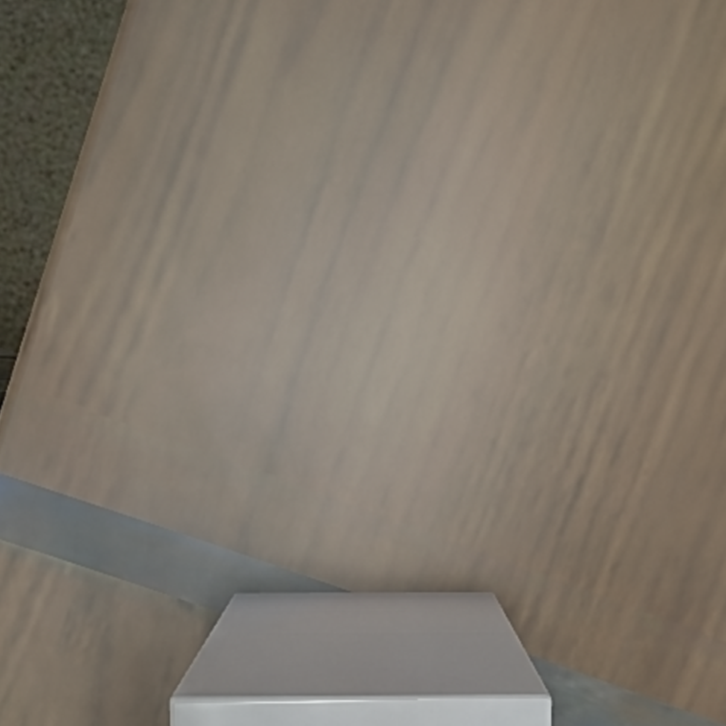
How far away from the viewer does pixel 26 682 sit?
196mm

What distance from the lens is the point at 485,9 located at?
197 millimetres

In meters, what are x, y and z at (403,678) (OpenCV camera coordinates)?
(0.007, 0.057, 0.138)

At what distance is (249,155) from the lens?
19.7cm

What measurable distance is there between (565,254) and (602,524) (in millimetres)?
67

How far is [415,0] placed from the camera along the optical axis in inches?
7.78

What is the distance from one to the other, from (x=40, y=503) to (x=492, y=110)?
0.147 m

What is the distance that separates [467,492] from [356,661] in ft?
0.200

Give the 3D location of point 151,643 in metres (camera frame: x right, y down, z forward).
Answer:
(-0.054, 0.071, 0.196)

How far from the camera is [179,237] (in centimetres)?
19.7

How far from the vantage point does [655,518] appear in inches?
7.68

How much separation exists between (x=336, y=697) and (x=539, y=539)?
82 mm

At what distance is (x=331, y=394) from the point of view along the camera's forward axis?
19.6 cm

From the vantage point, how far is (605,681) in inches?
7.67

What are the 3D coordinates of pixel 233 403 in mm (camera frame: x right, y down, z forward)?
(-32, 10, 197)

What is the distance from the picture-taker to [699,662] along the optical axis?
0.195 metres

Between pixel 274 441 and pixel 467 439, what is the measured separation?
48mm

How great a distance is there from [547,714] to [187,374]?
115mm
